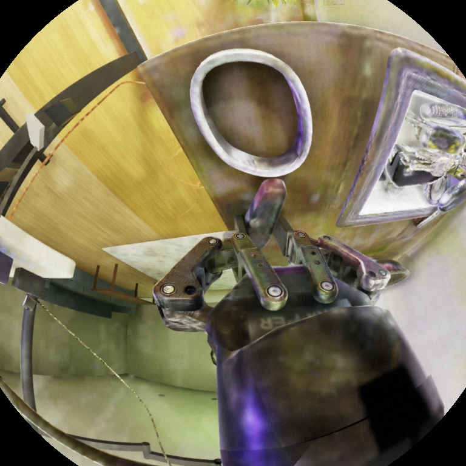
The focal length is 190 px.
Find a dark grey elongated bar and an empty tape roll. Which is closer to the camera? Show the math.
Dark grey elongated bar: pixel (264, 218), depth ≈ 14.9 cm
Empty tape roll: pixel (251, 164), depth ≈ 10.9 cm
Comparison: 10.9 < 14.9
Answer: empty tape roll
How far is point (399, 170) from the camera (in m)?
0.093
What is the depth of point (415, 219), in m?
0.172
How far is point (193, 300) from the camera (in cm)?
7.9
